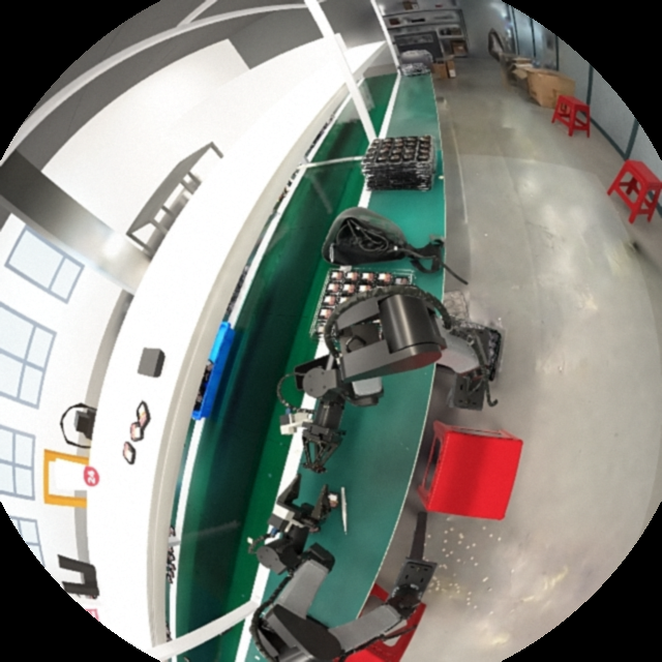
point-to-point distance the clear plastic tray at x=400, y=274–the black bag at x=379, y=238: 13.0 cm
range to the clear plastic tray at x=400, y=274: 73.1 cm
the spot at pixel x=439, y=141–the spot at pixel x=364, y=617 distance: 170.0 cm
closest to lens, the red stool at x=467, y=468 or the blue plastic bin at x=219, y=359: The red stool
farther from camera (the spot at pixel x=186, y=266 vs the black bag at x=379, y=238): The black bag at x=379, y=238
